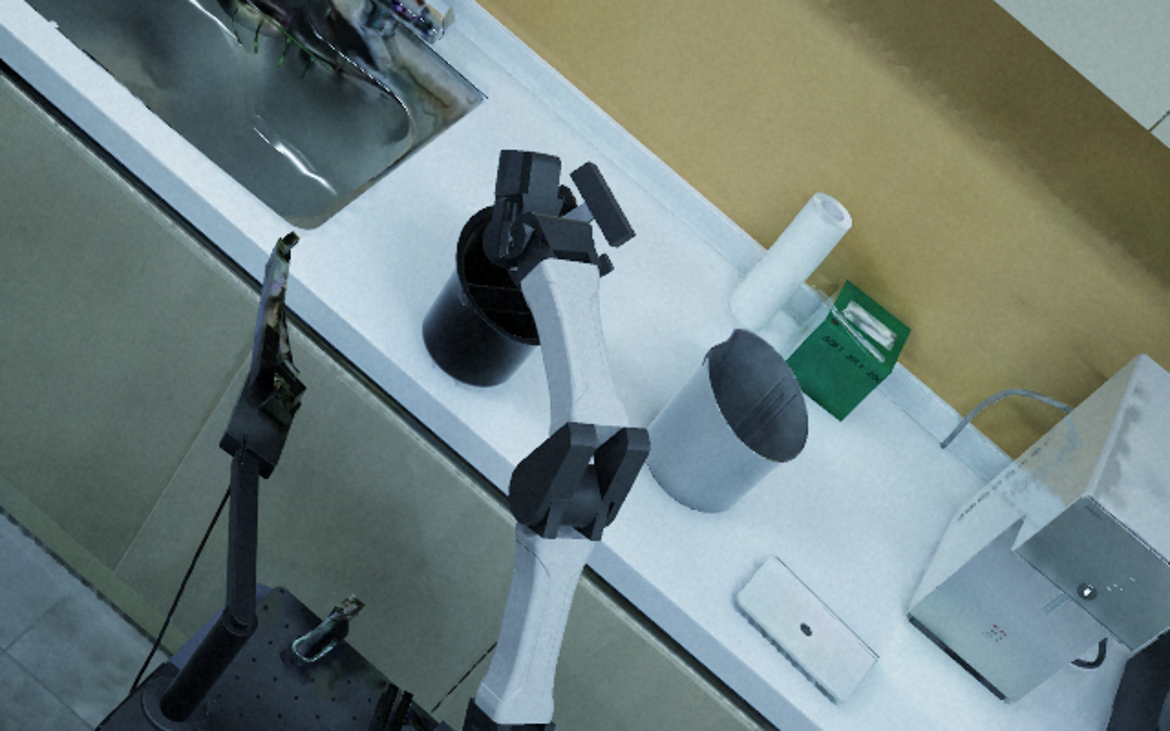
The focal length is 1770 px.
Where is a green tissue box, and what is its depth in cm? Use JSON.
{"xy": [832, 364], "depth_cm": 237.7}
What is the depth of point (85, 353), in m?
2.33
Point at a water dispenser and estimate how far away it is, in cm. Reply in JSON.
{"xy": [1053, 561], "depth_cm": 199.1}
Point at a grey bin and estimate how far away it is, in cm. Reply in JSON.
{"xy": [699, 441], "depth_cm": 210.2}
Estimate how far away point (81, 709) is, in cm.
256.0
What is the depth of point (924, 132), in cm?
232.1
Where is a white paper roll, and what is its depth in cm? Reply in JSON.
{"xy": [752, 306], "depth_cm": 241.8}
